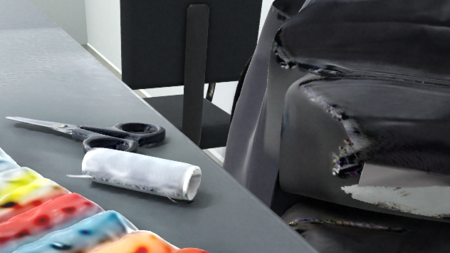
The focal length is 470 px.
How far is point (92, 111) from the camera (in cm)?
35.2
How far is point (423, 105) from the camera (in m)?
0.30
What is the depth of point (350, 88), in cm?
32.1
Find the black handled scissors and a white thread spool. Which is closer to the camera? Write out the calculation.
Black handled scissors: at (108, 140), depth ≈ 27.7 cm
White thread spool: at (129, 167), depth ≈ 21.9 cm
Depths: 21.9 < 27.7
Answer: white thread spool
